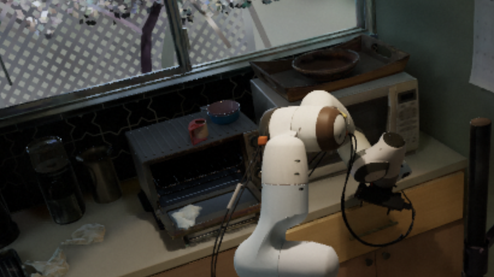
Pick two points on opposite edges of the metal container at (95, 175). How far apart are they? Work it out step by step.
Real span ≈ 21.3 cm
Edge pixels: (89, 148), (103, 203)
Span in the image = √((103 - 89)² + (203 - 148)²) = 57 px
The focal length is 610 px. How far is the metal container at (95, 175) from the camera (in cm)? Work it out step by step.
Depth = focal length × real span / span in the image = 610 × 21.3 / 57 = 227.9 cm
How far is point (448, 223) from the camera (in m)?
2.381
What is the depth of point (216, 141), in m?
2.045
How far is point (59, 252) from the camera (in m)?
1.974
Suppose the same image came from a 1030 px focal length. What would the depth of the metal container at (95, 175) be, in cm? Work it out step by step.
Depth = focal length × real span / span in the image = 1030 × 21.3 / 57 = 384.9 cm
